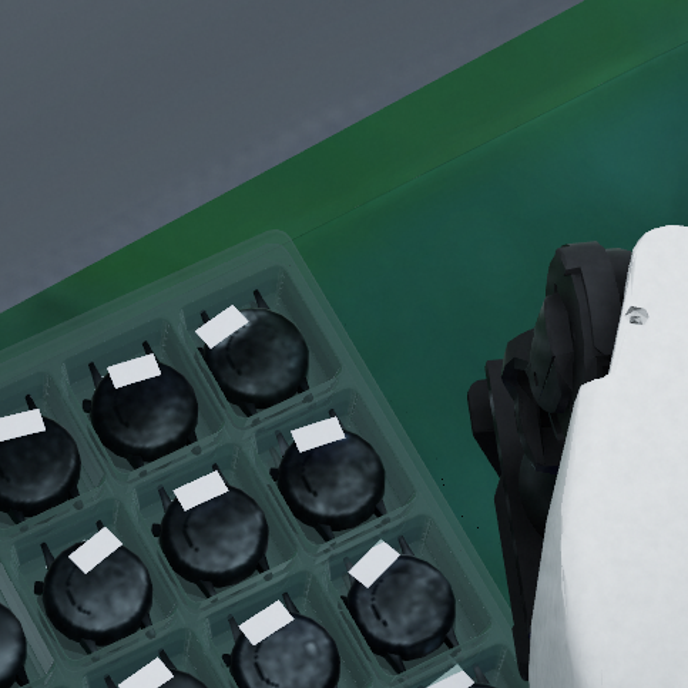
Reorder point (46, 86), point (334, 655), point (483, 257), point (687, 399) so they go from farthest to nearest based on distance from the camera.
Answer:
point (483, 257) → point (334, 655) → point (687, 399) → point (46, 86)

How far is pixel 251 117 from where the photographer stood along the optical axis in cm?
92.6

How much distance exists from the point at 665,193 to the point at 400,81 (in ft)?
2.837

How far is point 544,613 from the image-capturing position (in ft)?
4.143

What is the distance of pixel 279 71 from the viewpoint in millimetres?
932

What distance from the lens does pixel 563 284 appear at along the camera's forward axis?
1.310m

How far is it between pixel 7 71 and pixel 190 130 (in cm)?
4.3

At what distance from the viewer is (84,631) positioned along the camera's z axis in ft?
5.410

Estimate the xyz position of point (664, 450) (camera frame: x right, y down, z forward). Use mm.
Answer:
(96, 32, 1245)

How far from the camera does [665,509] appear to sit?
1.234 m

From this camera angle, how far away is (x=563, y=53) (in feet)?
6.003

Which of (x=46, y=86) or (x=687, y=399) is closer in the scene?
(x=46, y=86)

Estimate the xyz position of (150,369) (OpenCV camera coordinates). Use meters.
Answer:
(-0.080, 0.011, 1.699)

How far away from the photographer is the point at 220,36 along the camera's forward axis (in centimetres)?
93.5

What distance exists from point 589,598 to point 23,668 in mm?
474

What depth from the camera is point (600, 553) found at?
4.014ft

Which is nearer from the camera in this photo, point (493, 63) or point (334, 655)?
point (334, 655)

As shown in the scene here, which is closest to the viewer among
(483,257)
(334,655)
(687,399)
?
(687,399)

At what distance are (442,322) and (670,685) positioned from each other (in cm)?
57.1

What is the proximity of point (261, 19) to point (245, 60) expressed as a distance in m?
0.011

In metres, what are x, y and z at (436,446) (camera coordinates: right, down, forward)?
(0.039, 0.043, 1.738)

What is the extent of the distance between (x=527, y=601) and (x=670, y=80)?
0.470 meters

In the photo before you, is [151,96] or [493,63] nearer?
[151,96]
